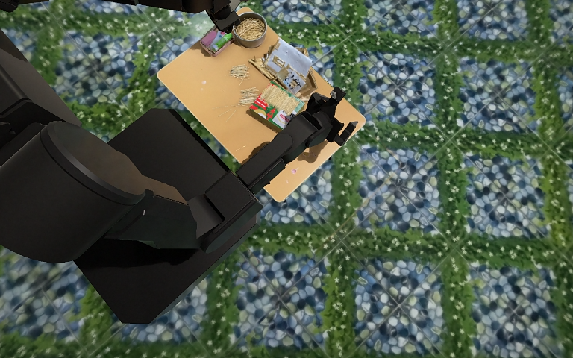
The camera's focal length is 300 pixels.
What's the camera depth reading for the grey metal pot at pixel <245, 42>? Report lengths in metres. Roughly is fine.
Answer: 1.01 metres.
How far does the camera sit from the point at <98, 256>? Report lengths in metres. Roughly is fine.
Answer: 1.02 metres.
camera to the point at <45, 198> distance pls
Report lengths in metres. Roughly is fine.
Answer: 0.28 metres.
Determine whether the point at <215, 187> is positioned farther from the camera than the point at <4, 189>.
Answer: Yes.
